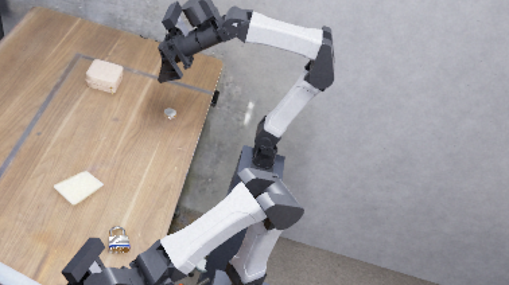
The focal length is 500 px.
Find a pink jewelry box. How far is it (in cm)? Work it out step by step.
Location: (103, 70)
Opposite edges: (86, 71), (121, 80)
Size in pixels = sqrt((121 - 86)^2 + (80 - 71)^2) = 36 px
True size ≈ 11.3 cm
Distance from the camera = focal length * true size / size in pixels = 500 * 11.3 / 36 = 156.9 cm
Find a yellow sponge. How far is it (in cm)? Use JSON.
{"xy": [85, 182], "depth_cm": 135.1}
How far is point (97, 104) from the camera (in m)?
1.58
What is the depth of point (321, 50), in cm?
120.6
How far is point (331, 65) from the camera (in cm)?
123.0
